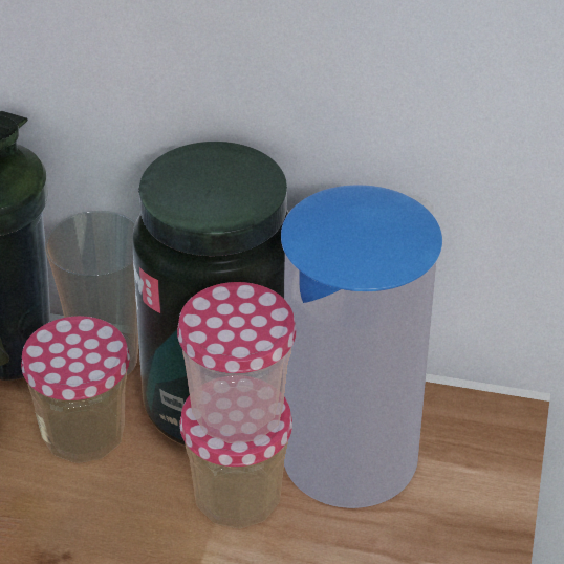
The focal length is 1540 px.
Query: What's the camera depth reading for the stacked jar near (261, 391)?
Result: 111.2cm.
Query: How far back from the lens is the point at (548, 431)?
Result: 135.2cm.
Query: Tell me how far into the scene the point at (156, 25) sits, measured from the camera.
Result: 115.7cm.
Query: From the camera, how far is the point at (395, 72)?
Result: 113.9cm.
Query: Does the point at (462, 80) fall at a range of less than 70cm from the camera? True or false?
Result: False.
